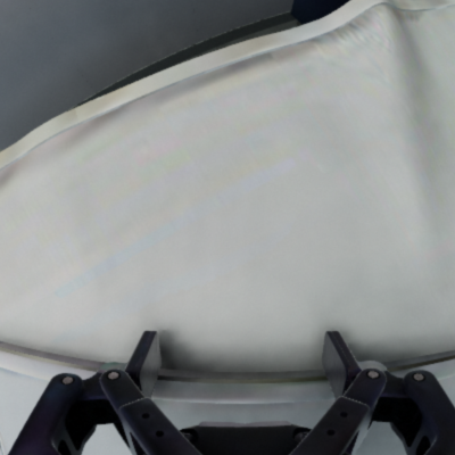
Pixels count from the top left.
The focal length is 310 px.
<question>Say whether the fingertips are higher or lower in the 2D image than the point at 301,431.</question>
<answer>The fingertips are higher in the 2D image.</answer>
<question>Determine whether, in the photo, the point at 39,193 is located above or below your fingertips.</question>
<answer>In the photo, the point at 39,193 is above the fingertips.</answer>
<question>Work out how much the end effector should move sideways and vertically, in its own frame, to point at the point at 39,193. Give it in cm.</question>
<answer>The gripper should go 12.6 centimetres left and 7.8 centimetres up.</answer>
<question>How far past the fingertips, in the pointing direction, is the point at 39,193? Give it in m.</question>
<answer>Roughly 0.017 metres ahead of the tips.</answer>
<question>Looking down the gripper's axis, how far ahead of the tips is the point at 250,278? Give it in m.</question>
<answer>Estimated 0.006 metres.</answer>
